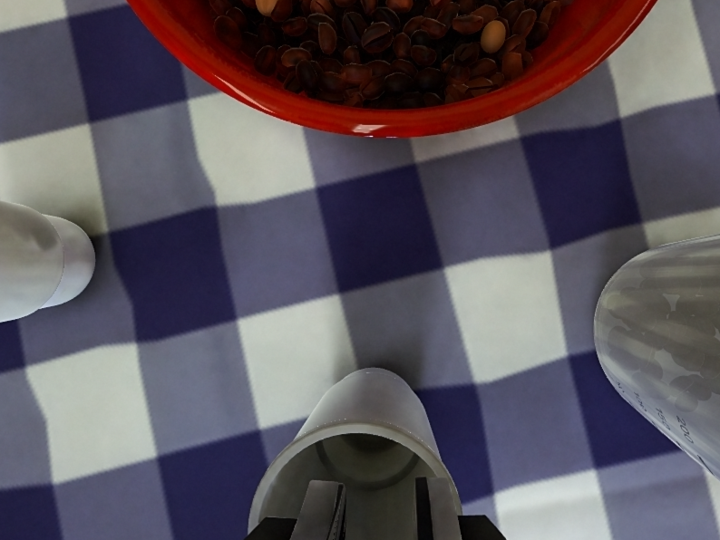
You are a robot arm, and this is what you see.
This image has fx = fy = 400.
**Depth check: which is nearer the camera, the red bowl located at x=612, y=4 or the surface at x=16, y=351? Answer in a sentence.**
Of the red bowl located at x=612, y=4 and the surface at x=16, y=351, the lower depth value goes to the red bowl located at x=612, y=4.

**If you stretched a string from the surface at x=295, y=86 straight to the red bowl located at x=612, y=4, how long would it be? Answer in a sentence.**
The segment joining the surface at x=295, y=86 and the red bowl located at x=612, y=4 has a length of 0.092 metres.

**What depth does the camera see the surface at x=411, y=305 at? Answer in a sentence.**
From the viewpoint of this photo, the surface at x=411, y=305 is 0.154 metres away.

**Depth to the surface at x=418, y=531, please. Answer in a sentence.**
The camera's distance to the surface at x=418, y=531 comes out to 0.057 metres.

